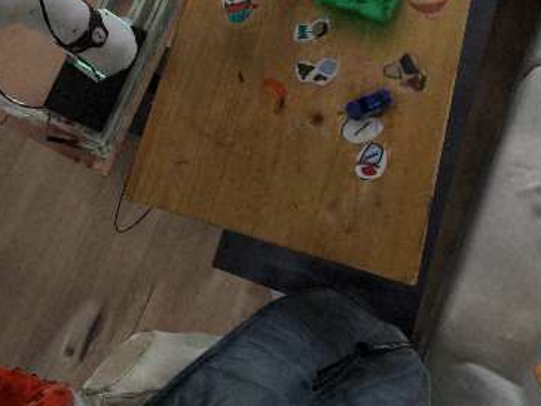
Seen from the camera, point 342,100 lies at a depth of 532 millimetres.
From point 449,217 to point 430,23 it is 994 millimetres.
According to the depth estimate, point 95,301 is 1810 millimetres from the camera.
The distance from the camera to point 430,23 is 495 millimetres.
